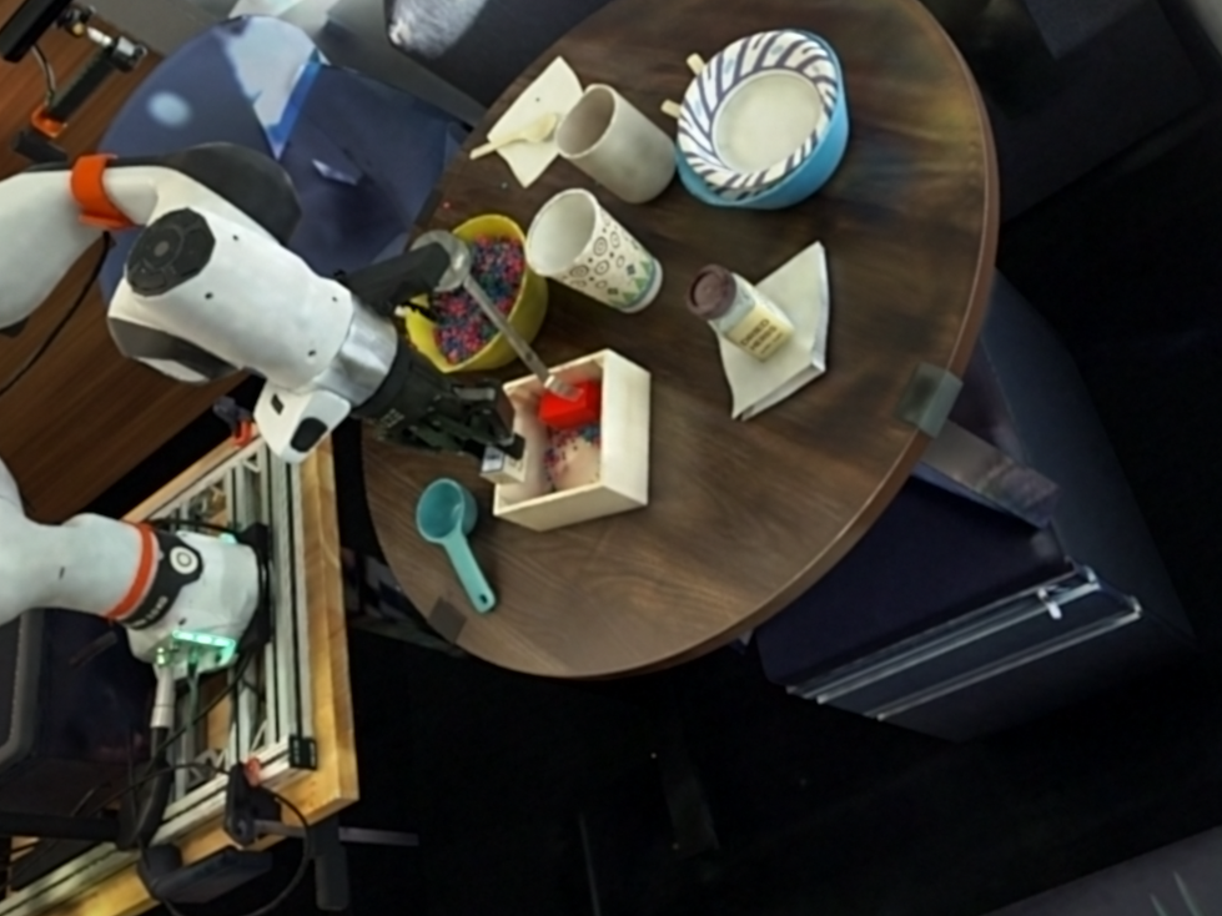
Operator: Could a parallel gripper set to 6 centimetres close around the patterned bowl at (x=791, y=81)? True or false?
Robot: False
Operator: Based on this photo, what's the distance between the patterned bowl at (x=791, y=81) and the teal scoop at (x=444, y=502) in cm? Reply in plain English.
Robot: Between the patterned bowl at (x=791, y=81) and the teal scoop at (x=444, y=502), the distance is 53.9 centimetres.
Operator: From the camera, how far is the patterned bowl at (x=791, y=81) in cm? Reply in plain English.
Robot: In this image, the depth of the patterned bowl at (x=791, y=81) is roughly 109.4 centimetres.
